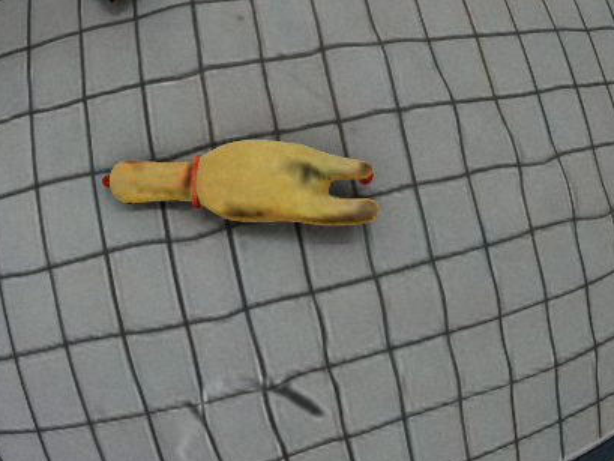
Q1. If you stretched a string from the spot at pixel [554, 352] straight to the yellow rubber chicken at [264, 170], how long would it be?
A: 4.7 inches B: 8.9 inches
A1. B

Q2. What's the camera depth reading for the yellow rubber chicken at [264, 170]?
A: 4.1 inches B: 8.6 inches C: 1.9 inches
A2. B

Q3. What is the distance between the camera and the spot at pixel [503, 77]?
A: 16.8 inches B: 11.1 inches
A3. B

Q4. The spot at pixel [228, 75] is how far from the camera?
A: 5.4 inches B: 10.2 inches
A4. B

Q5. Where along the depth axis is the spot at pixel [554, 352], counting from the camera?
A: 4.3 inches B: 17.2 inches C: 6.8 inches D: 10.8 inches
A5. D

Q6. Please report the distance between the lens and the spot at pixel [422, 30].
A: 6.1 inches B: 10.9 inches
A6. B

Q7. Guess how far the spot at pixel [493, 374] is from the lens.
A: 22.7 inches B: 48.7 inches C: 10.6 inches D: 104.5 inches
A7. C

